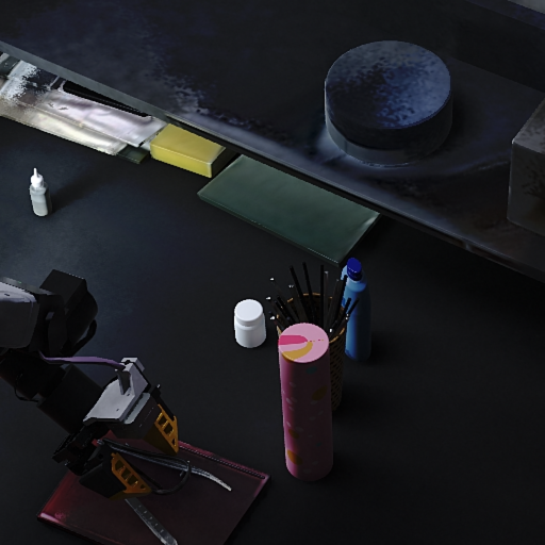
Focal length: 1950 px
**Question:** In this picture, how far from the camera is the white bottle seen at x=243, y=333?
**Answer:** About 2.15m.

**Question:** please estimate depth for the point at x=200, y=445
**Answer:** About 2.09m.

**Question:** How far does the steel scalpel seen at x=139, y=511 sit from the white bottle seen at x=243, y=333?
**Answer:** About 0.25m.

